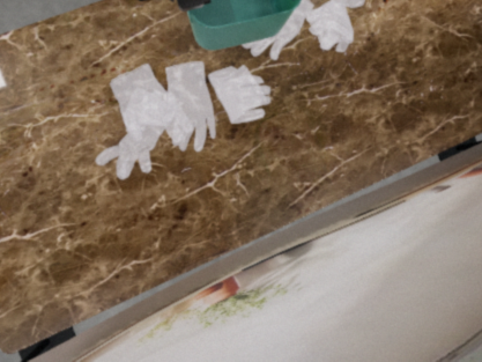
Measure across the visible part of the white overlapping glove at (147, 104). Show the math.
Real size ~ 11.5 cm
Edges: (121, 114), (166, 98)
Size in pixels = sqrt((166 - 121)**2 + (114 - 98)**2) = 48 px
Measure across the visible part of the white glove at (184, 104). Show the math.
Real size ~ 17.9 cm
Edges: (178, 64), (190, 135)
Size in pixels = sqrt((190 - 178)**2 + (135 - 64)**2) = 72 px
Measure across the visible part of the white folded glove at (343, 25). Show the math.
Real size ~ 12.6 cm
Edges: (330, 1), (352, 42)
Size in pixels = sqrt((352 - 330)**2 + (42 - 1)**2) = 47 px
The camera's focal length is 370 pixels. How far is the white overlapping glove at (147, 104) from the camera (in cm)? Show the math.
Distance from the camera = focal length * real size / size in pixels = 370 * 11.5 / 48 = 88.6 cm
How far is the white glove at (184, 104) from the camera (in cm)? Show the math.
Distance from the camera = focal length * real size / size in pixels = 370 * 17.9 / 72 = 92.0 cm
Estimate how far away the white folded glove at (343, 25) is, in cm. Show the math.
Distance from the camera = focal length * real size / size in pixels = 370 * 12.6 / 47 = 99.2 cm
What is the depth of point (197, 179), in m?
0.931
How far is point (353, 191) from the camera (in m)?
0.986
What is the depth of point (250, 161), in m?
0.953
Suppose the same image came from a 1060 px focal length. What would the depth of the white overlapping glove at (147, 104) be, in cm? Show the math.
Distance from the camera = focal length * real size / size in pixels = 1060 * 11.5 / 48 = 254.0 cm
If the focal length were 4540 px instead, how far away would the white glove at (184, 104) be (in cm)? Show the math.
Distance from the camera = focal length * real size / size in pixels = 4540 * 17.9 / 72 = 1128.7 cm
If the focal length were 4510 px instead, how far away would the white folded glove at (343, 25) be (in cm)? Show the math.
Distance from the camera = focal length * real size / size in pixels = 4510 * 12.6 / 47 = 1209.1 cm
